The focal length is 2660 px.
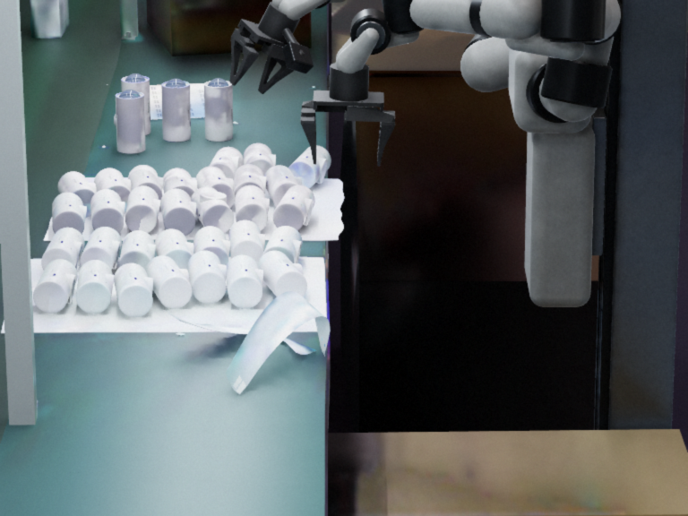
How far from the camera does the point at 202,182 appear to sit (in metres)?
4.147

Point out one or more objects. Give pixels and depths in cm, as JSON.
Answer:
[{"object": "white cylinder", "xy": [147, 200], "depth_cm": 402.7}, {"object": "curled paper strip", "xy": [282, 320], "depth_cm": 345.9}]

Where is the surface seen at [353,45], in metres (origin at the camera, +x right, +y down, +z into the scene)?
(0.013, -0.303, 3.791)

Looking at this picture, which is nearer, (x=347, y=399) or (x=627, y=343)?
(x=627, y=343)

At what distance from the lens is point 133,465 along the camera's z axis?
3180mm

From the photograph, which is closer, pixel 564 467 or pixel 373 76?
pixel 564 467

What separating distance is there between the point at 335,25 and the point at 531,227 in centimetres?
120.6

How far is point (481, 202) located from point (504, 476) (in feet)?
3.324

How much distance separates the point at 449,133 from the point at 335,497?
114.6 centimetres

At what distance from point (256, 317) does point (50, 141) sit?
0.962 m

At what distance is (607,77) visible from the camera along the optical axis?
3.866 meters

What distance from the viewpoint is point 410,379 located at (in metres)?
4.976

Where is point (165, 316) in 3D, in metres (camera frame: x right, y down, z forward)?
(-0.247, 0.081, 3.673)

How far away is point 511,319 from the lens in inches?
194.46

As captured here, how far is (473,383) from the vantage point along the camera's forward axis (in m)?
4.980

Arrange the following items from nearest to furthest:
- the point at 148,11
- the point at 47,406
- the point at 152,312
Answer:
the point at 47,406, the point at 152,312, the point at 148,11

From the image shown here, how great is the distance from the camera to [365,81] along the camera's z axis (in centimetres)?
382.2

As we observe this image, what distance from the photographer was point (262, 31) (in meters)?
4.333
